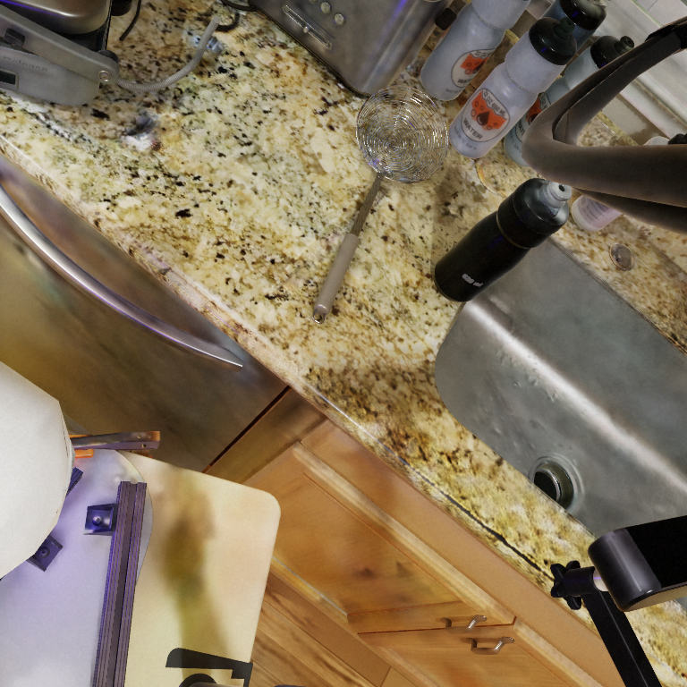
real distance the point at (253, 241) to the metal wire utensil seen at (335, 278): 4.3 inches
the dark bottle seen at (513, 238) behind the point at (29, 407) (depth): 19.4 inches
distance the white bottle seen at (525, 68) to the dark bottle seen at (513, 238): 10.5 inches
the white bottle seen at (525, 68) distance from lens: 34.5 inches
